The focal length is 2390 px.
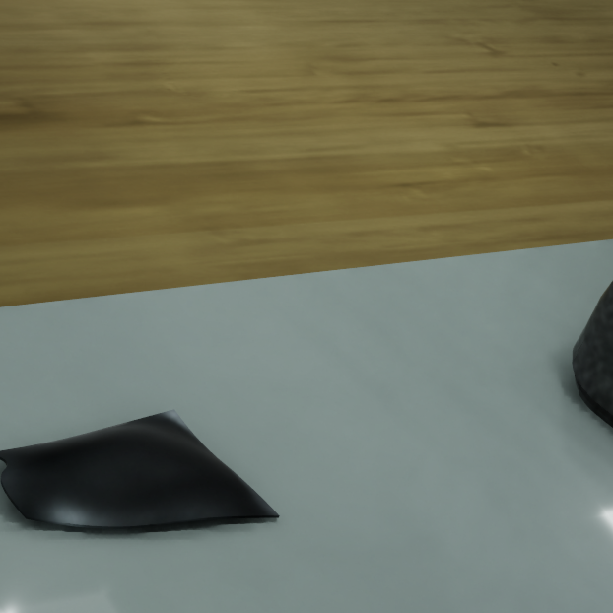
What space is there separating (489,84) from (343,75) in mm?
48

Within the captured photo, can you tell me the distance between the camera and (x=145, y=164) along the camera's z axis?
0.581 meters

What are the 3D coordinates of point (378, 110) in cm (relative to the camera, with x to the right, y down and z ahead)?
(1.9, -5.2, 64.0)

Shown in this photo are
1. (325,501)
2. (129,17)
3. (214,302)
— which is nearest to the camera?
(325,501)

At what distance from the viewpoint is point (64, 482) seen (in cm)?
45.7

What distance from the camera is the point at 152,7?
25.45 inches

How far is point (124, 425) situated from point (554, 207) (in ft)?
0.602

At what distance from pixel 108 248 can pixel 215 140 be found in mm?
65

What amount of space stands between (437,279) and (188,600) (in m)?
0.146

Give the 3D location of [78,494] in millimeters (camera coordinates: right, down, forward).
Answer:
(-44, 36, 457)

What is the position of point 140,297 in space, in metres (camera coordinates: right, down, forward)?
(-0.037, -0.002, 0.527)

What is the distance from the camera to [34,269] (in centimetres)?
53.0

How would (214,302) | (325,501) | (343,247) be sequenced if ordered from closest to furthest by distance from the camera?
(325,501) → (214,302) → (343,247)

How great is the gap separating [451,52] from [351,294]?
0.485ft

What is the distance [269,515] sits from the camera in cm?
47.7

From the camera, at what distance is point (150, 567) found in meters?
0.456

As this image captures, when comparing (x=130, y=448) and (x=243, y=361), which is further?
(x=243, y=361)

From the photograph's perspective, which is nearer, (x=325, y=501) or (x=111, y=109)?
(x=325, y=501)

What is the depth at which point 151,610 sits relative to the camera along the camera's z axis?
446mm

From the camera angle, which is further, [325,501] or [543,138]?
[543,138]

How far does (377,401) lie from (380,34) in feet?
0.598

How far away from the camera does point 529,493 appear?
51.5 cm

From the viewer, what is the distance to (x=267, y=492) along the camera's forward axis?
19.12 inches
